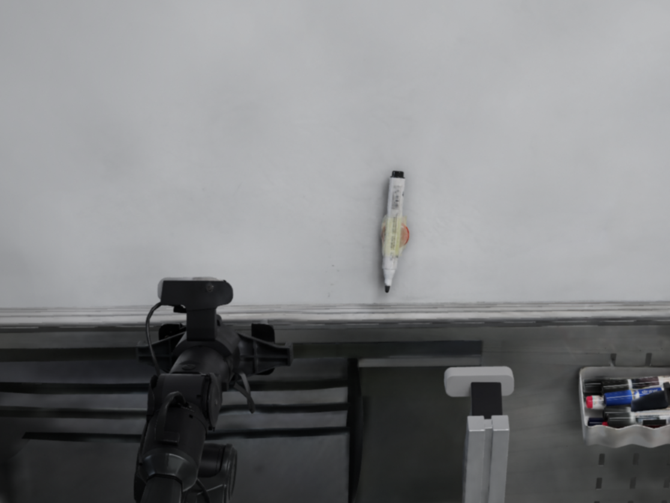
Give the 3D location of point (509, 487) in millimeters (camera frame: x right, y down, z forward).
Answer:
(204, 275, 3640)

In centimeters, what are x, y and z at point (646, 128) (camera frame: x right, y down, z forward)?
(33.6, -13.2, 336.2)

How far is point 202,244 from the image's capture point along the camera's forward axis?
11.010ft

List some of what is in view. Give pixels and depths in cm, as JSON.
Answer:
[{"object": "pen", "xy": [653, 420], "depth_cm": 344.5}, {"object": "marker", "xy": [392, 223], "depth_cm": 333.1}]

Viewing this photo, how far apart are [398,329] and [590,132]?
308 mm

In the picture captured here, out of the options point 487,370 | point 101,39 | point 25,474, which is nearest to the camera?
point 487,370

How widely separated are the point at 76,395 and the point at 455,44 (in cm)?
58.2

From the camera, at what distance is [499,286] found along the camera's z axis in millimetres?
3364

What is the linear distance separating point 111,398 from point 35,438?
0.357ft

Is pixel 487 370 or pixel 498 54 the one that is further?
pixel 498 54

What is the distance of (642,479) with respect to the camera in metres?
3.638

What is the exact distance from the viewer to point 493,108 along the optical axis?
3.357 meters

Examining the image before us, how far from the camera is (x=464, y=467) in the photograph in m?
3.078

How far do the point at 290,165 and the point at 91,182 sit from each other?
214mm

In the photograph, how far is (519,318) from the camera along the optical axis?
3361 mm

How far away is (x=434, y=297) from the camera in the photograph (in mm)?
3363

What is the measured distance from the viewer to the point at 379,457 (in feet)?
11.780

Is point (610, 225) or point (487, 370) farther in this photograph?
point (610, 225)
